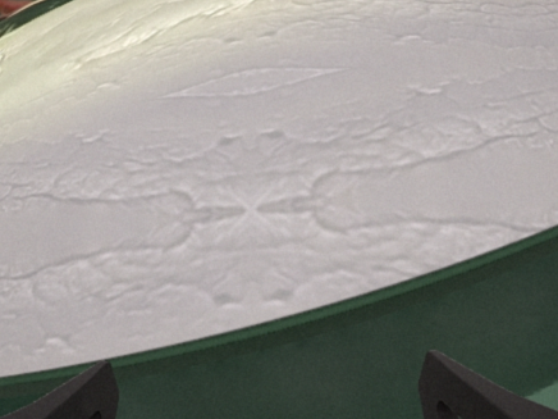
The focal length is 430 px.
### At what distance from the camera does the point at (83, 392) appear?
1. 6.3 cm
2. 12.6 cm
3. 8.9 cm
3

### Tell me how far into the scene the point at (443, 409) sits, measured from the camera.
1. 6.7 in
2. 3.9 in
2

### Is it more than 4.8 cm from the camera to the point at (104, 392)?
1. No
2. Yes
2

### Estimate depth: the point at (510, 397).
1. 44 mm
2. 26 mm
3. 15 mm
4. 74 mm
4

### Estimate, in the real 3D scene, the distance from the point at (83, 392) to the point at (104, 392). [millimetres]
14 mm

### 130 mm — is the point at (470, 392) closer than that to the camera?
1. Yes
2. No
1

